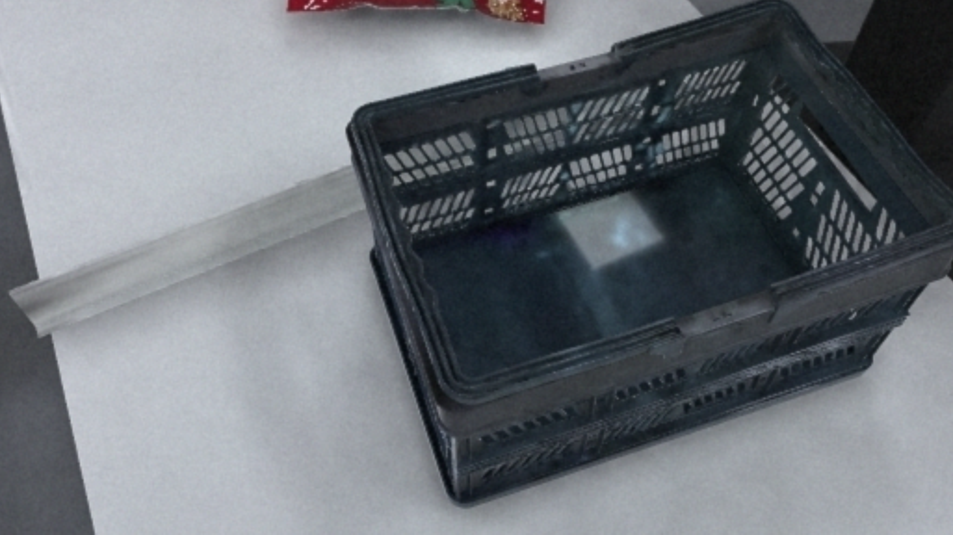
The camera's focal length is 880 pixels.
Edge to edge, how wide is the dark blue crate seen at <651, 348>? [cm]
The real width of the dark blue crate seen at <651, 348> is about 30.8 centimeters.
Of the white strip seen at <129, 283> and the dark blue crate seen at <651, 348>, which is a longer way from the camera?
For the white strip seen at <129, 283> versus the dark blue crate seen at <651, 348>, the deeper object is the white strip.
